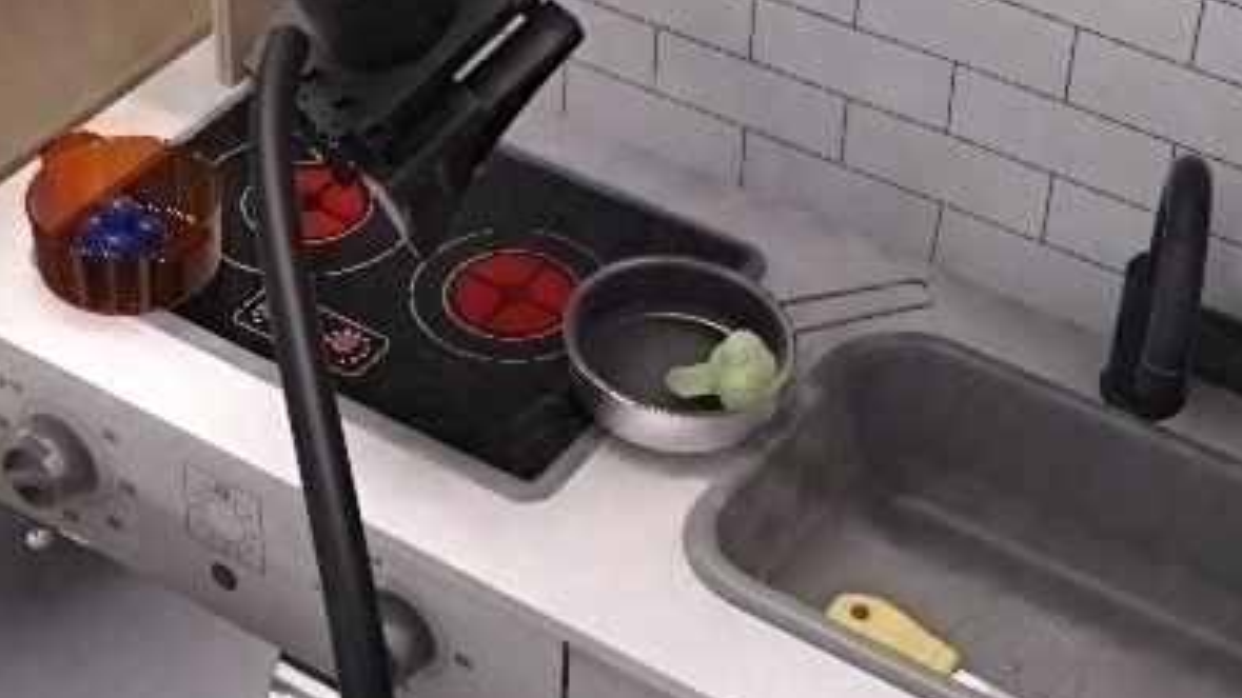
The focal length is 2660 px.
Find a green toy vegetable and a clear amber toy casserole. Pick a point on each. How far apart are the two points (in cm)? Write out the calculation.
Green toy vegetable: pixel (750, 361), depth ≈ 109.5 cm
Clear amber toy casserole: pixel (194, 219), depth ≈ 120.3 cm
Gap across the image ≈ 24.9 cm
Depth gap = 120.3 - 109.5 = 10.8 cm
Straight-line distance = √(gap across the image² + depth gap²) = √(24.9² + 10.8²) = 27.1 cm
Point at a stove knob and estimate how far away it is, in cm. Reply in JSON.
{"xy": [48, 453], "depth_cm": 115.4}
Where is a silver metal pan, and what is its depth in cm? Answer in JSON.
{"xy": [687, 304], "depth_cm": 115.5}
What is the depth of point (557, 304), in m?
1.16
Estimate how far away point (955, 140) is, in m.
1.16
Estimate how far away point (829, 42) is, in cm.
117.0
